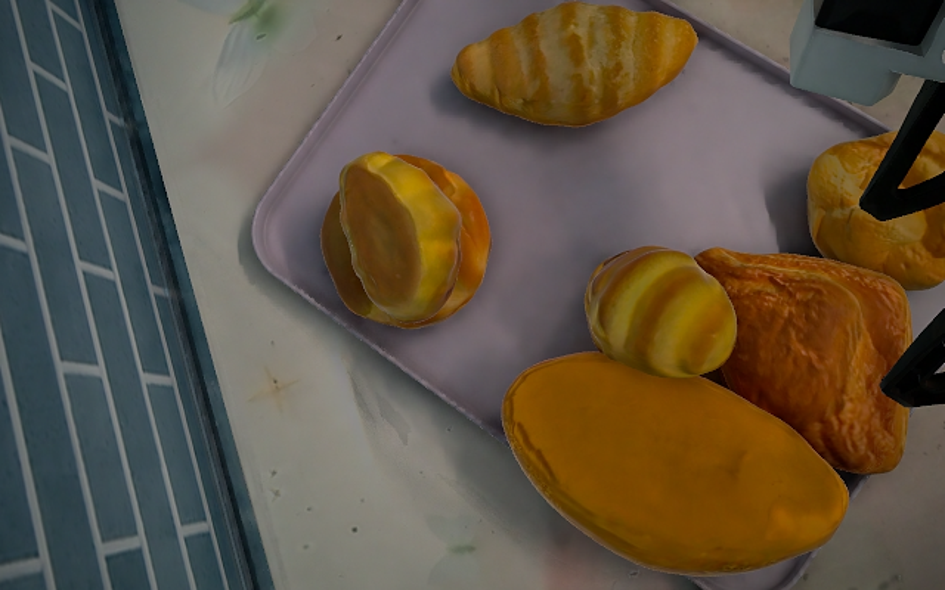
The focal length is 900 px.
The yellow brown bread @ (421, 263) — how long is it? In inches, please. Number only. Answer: 3.8
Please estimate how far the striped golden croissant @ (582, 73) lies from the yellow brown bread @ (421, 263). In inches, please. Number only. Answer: 5.5
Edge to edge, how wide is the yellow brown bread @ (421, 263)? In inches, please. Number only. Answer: 2.5
